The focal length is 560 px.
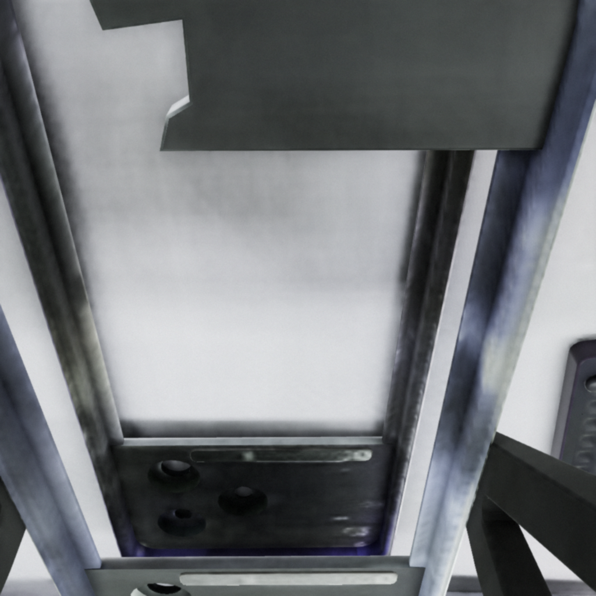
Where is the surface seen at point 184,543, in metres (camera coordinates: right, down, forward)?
(-0.036, 0.078, 0.177)

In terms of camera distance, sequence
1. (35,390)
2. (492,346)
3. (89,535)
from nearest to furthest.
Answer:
(492,346), (89,535), (35,390)

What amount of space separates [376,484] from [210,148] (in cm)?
12.4

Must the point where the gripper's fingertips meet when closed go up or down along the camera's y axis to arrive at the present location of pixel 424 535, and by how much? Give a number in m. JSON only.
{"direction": "down", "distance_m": 0.020}

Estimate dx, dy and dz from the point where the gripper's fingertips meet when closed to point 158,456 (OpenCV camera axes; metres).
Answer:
(-0.028, 0.013, 0.042)

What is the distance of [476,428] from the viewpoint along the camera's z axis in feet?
0.298

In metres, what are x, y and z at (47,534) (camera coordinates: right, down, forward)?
(-0.049, 0.046, 0.108)

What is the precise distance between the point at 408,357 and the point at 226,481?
0.066 metres

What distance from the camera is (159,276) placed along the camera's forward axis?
12.3cm

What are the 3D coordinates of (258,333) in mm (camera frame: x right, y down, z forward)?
(-9, 8, 133)

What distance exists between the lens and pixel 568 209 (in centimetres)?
11.2

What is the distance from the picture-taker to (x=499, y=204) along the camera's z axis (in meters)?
0.072

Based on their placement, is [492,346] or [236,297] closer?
[492,346]

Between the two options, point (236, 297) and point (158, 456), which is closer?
point (236, 297)

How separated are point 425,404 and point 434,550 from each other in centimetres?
3.9

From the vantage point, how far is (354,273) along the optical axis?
122mm

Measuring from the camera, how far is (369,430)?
15.4 cm

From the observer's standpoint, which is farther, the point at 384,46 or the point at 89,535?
the point at 89,535

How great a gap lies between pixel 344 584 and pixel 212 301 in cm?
7.2

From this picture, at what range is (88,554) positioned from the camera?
0.122 m

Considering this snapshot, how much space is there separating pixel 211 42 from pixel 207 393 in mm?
103

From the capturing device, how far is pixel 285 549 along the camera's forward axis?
17.9 cm

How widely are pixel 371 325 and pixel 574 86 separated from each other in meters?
0.079

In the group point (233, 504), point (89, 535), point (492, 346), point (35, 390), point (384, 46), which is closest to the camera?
point (384, 46)

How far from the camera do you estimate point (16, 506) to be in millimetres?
100

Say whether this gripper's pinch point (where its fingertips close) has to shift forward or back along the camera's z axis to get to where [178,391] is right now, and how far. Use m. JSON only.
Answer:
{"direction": "forward", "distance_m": 0.036}

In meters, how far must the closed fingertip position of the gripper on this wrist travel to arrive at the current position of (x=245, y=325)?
0.032
